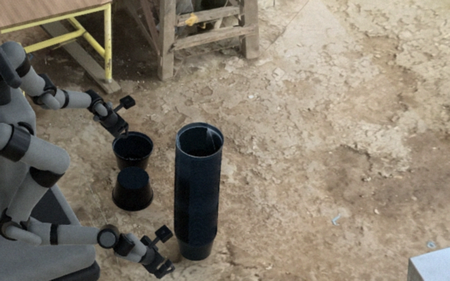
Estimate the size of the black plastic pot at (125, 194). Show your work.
Real size ≈ 15.6 cm
Edges: (132, 166), (132, 211)
Size in the image = 211 - 166 = 45 px
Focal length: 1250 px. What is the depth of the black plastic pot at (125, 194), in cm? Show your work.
Depth = focal length × real size / size in the image = 1250 × 15.6 / 45 = 433.3 cm
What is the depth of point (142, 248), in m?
3.808
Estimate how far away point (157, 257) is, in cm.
385.1
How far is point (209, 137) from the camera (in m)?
3.892
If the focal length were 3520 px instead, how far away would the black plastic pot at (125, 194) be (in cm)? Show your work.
Depth = focal length × real size / size in the image = 3520 × 15.6 / 45 = 1220.3 cm
